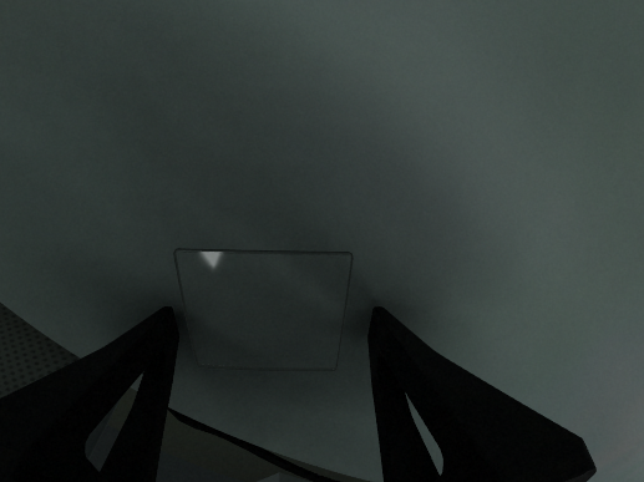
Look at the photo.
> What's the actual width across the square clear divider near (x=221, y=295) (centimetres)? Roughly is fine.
~5 cm
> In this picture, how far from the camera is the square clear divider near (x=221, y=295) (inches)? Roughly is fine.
~4 in
